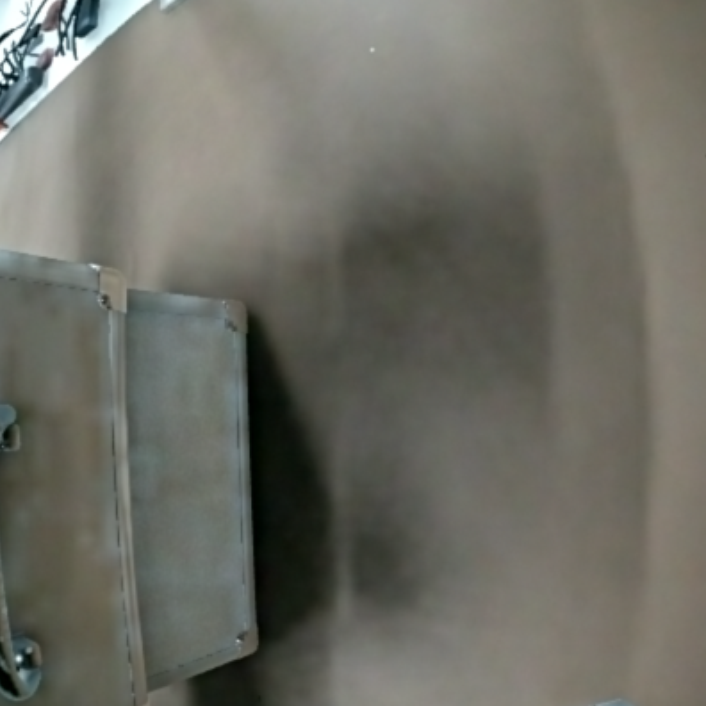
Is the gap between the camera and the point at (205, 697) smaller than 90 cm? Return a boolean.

true

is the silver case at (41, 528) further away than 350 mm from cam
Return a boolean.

false

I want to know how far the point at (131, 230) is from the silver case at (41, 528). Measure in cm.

Straight line: 34.4 cm.

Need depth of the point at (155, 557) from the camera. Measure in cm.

Roughly 30.3 cm.

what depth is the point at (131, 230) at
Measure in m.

The depth is 0.484 m.

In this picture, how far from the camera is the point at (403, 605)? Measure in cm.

The depth is 30.3 cm.

